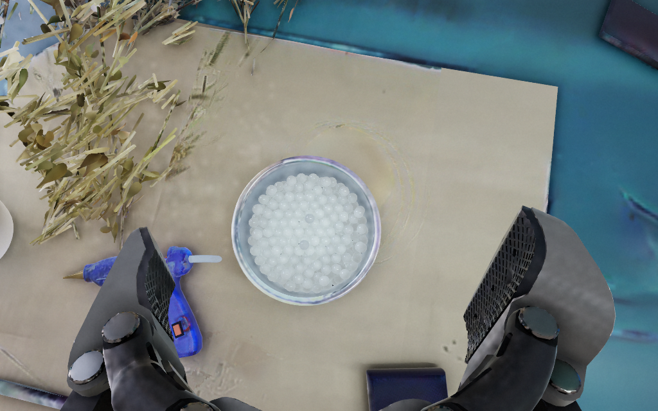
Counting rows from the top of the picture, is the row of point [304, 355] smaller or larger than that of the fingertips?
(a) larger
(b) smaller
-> a
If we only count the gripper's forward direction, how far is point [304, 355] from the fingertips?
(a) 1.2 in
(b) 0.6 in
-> a
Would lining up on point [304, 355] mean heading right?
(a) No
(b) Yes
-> a
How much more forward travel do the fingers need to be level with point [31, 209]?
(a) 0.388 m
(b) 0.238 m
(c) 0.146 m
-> c
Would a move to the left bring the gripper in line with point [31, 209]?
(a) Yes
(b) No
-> a
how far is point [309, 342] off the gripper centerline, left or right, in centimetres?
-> Left 1.9 cm
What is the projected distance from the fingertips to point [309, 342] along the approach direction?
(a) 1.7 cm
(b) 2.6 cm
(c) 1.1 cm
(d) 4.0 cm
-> d
